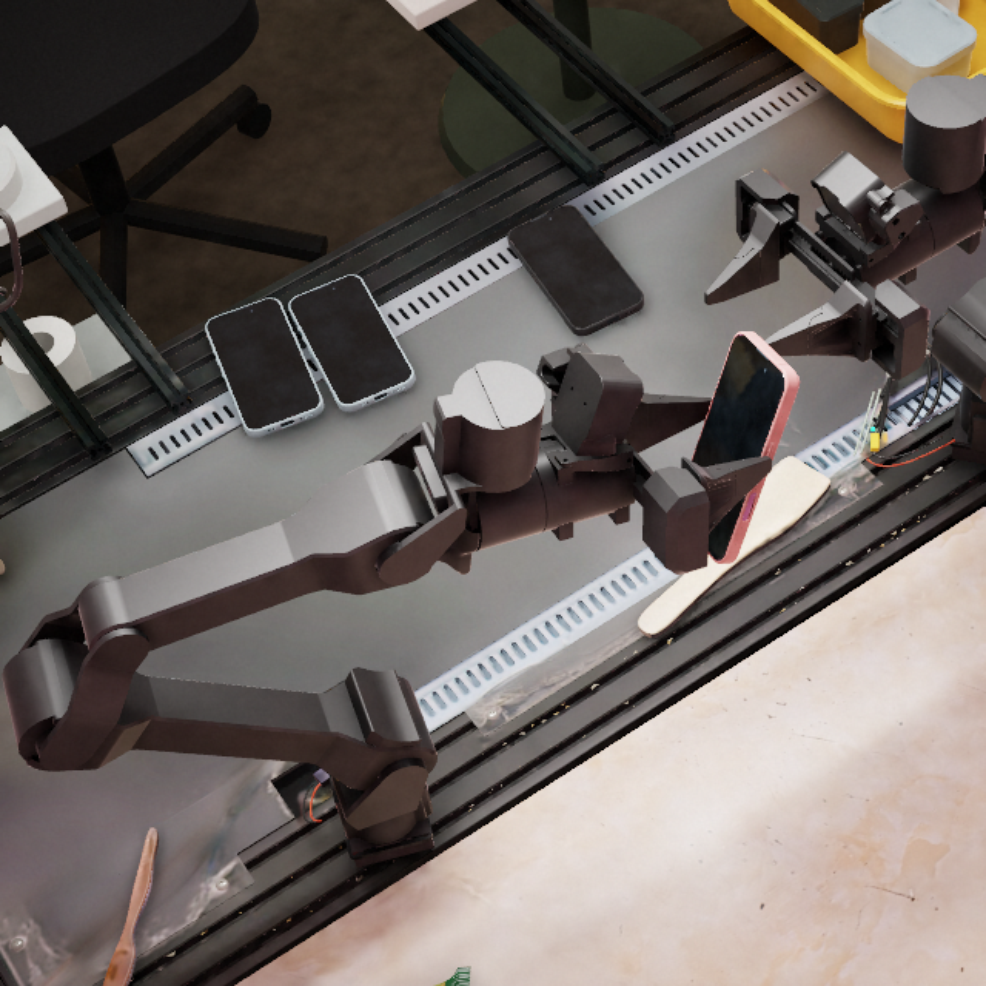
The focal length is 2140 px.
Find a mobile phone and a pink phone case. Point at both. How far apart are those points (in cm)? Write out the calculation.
Mobile phone: pixel (339, 335), depth: about 195.6 cm
Pink phone case: pixel (791, 385), depth: about 139.1 cm
Gap in the image plane: about 34.2 cm
Depth gap = 195.6 - 139.1 = 56.5 cm
Distance = sqrt(gap in the image plane^2 + depth gap^2) = sqrt(34.2^2 + 56.5^2) = 66.0 cm
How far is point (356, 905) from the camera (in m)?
1.618
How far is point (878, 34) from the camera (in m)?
2.056
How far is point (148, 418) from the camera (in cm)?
194.4
